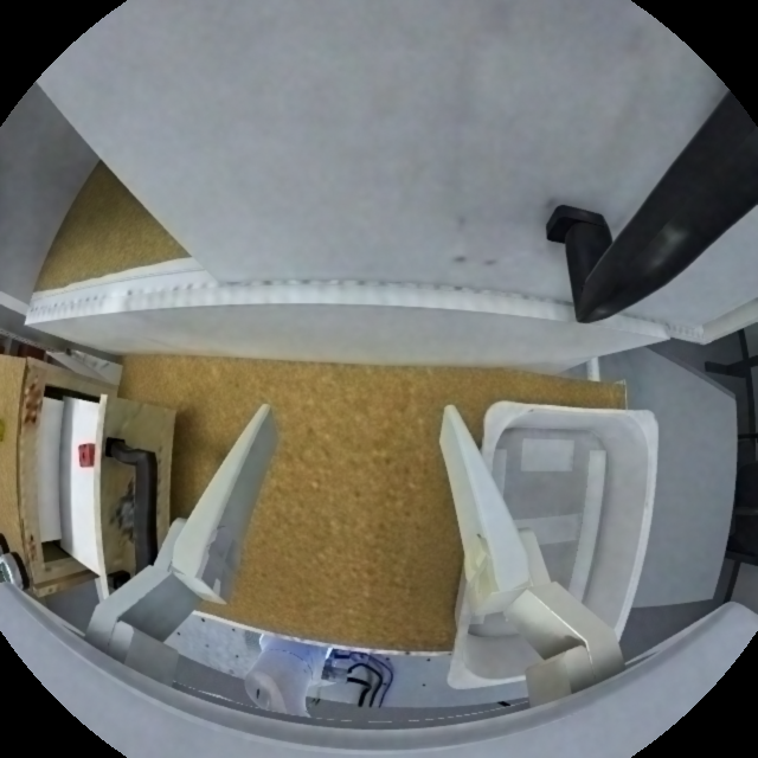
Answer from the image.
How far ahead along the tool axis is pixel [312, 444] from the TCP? 25.0cm
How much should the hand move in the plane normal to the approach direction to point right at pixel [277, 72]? left by 3.0cm, up by 13.4cm
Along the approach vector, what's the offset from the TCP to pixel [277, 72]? 3.0cm
